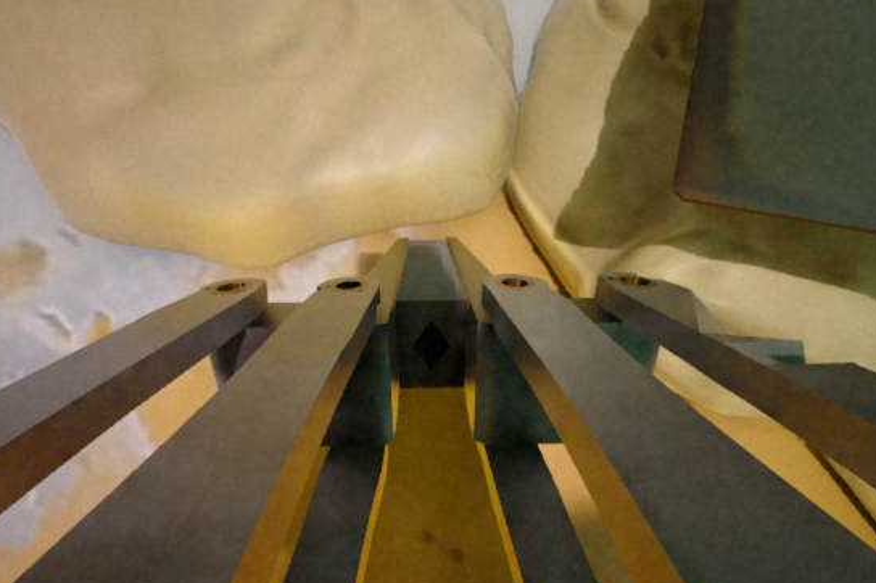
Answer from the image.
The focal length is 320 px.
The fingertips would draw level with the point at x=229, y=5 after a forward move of 37 mm.
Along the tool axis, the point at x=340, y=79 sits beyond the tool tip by 22 mm.
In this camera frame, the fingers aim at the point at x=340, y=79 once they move up.
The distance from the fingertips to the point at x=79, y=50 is 156 mm.
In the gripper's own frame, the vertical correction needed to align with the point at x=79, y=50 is 77 mm up.
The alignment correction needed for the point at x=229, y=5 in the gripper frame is 77 mm left and 95 mm up.
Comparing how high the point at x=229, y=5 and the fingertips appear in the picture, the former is higher.
